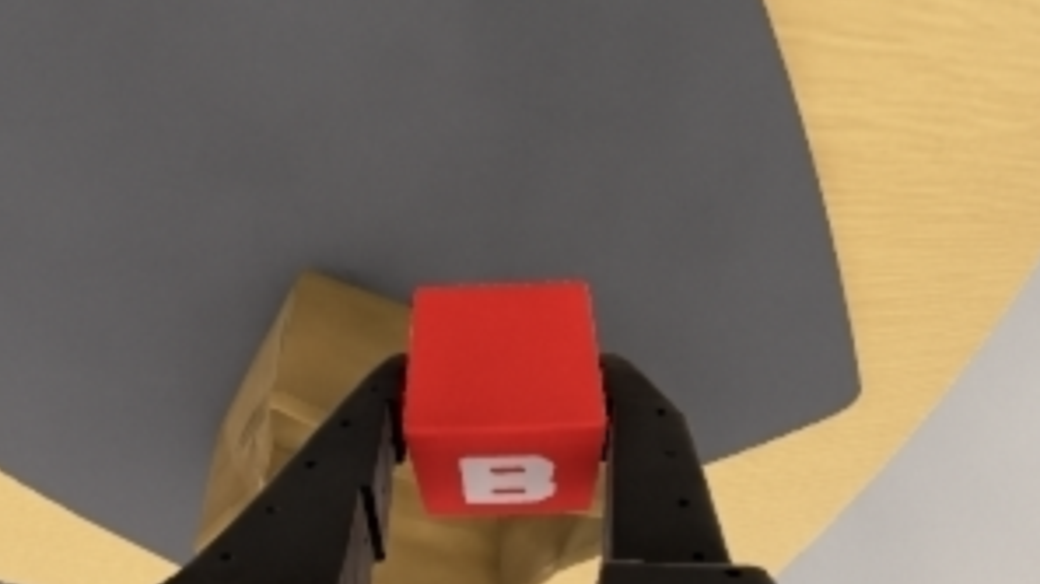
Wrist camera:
width of the red cube? No need to be exact.
3 cm.
the depth at the dark grey mat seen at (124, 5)?
1: 29 cm
2: 63 cm
3: 13 cm
3: 13 cm
How far away from the viewer does the red cube sit?
1: 7 cm
2: 3 cm
3: 10 cm
4: 4 cm
3: 10 cm
